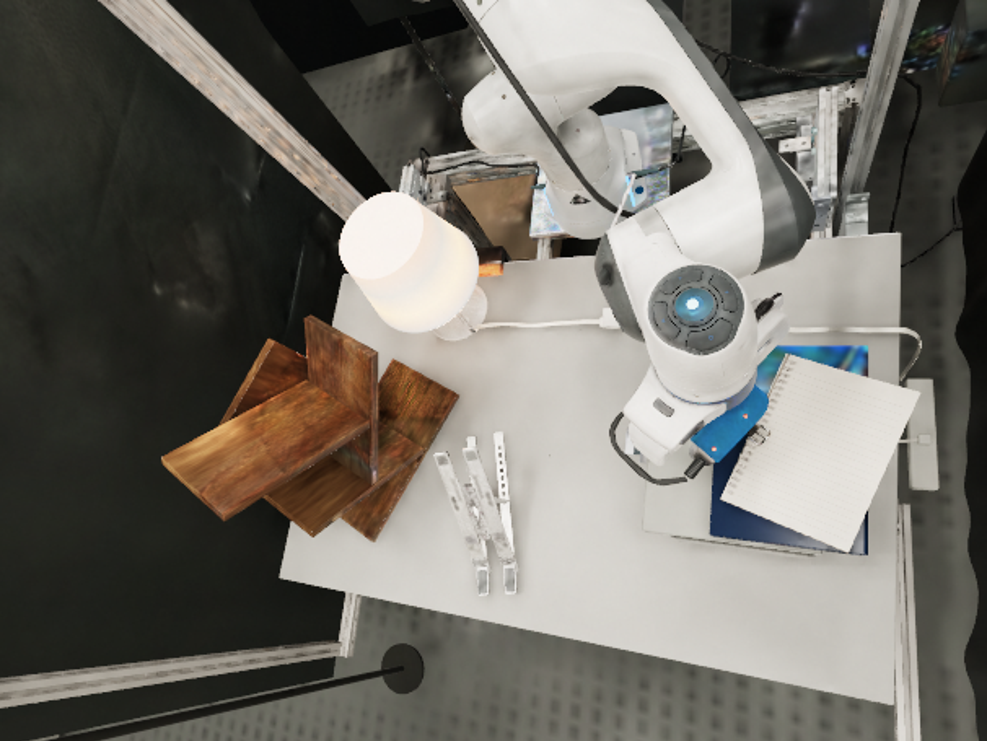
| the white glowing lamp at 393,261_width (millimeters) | 183 |
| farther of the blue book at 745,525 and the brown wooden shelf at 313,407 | brown wooden shelf |
